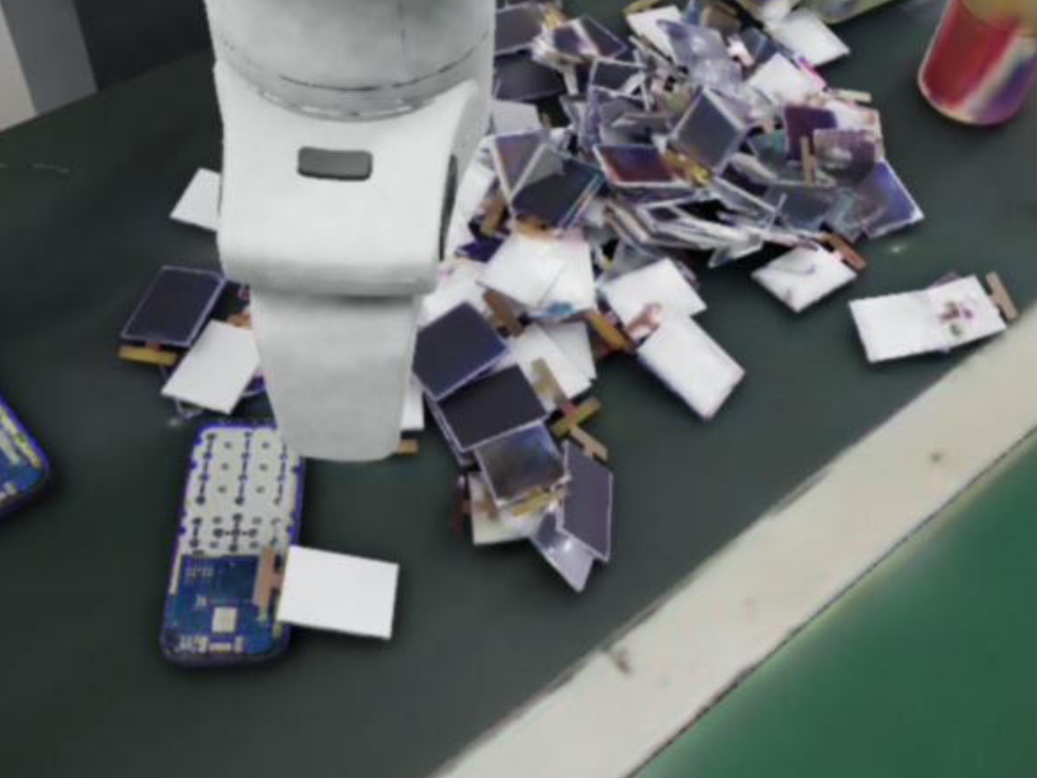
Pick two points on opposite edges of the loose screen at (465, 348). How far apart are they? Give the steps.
True span ≈ 3.5 cm
Edges: (441, 314), (481, 372)
Span in the image = √((481 - 441)² + (372 - 314)²) = 70 px
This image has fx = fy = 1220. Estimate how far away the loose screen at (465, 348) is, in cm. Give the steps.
Depth = focal length × true span / span in the image = 1220 × 3.5 / 70 = 61.0 cm
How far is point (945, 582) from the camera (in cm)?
56.0
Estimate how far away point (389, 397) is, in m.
0.389
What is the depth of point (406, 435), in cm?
56.2
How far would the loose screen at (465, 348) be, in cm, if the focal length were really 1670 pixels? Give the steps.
Depth = focal length × true span / span in the image = 1670 × 3.5 / 70 = 83.5 cm
